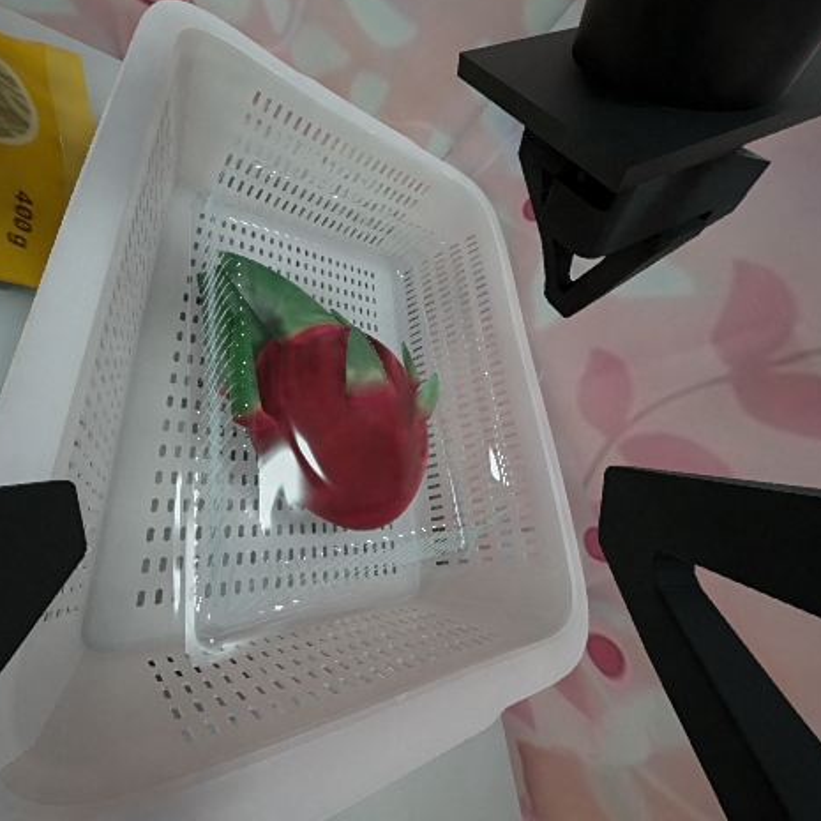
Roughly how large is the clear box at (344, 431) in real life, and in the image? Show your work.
Physical size ≈ 21.8 cm
Endpoints: (340, 619), (350, 199)
Size in pixels = √((350 − 340)² + (619 − 199)²) = 420 px
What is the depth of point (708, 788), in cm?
20.8
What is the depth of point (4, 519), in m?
0.056
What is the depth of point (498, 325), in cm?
29.5
